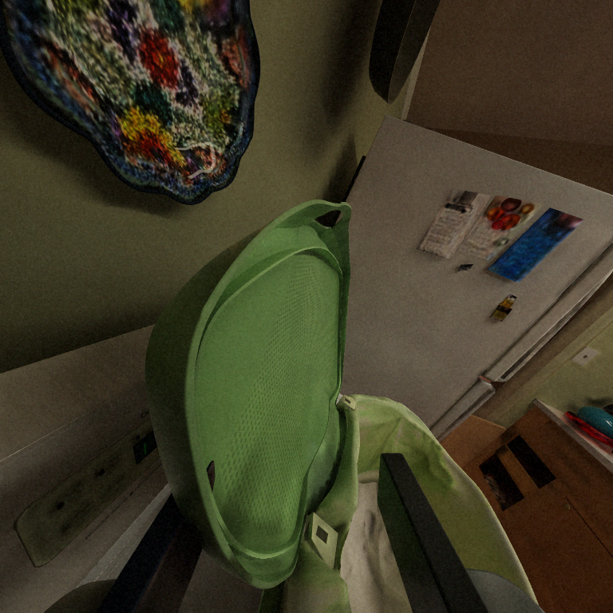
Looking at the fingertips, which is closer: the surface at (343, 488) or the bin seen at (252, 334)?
The bin seen at (252, 334) is nearest.

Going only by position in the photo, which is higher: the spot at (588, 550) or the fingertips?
The fingertips are higher in the photo.

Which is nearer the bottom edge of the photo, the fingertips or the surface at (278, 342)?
The fingertips are closer to the bottom edge than the surface at (278, 342).

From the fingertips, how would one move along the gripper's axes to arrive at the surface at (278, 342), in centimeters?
That's 1.6 centimetres left, 3.0 centimetres up and 6.0 centimetres forward.

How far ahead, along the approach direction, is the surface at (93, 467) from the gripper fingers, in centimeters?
About 5.6 centimetres along the axis.

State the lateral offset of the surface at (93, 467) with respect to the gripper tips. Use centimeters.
From here, 14.5 centimetres left.

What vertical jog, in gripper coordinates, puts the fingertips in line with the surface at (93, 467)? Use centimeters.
The up/down offset of the surface at (93, 467) from the tool axis, in the tool frame, is 5.8 centimetres down.

